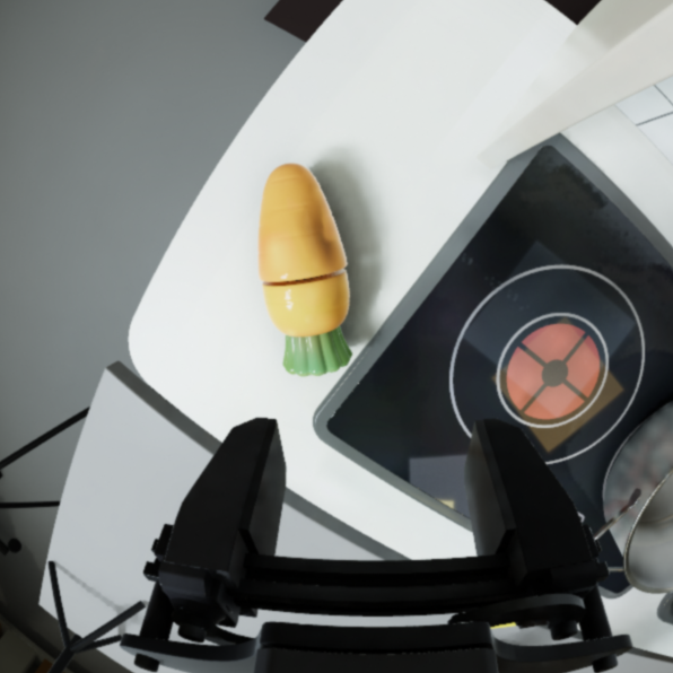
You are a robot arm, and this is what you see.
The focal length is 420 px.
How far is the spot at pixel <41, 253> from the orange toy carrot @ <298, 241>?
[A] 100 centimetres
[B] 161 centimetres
A
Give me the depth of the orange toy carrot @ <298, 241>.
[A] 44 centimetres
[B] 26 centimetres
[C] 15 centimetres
C
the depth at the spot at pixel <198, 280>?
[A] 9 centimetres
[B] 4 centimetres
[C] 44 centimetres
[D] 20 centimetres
D
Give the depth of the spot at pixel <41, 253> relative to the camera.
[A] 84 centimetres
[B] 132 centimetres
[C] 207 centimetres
A
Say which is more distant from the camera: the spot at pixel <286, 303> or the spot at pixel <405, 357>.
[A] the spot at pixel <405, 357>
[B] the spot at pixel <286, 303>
A
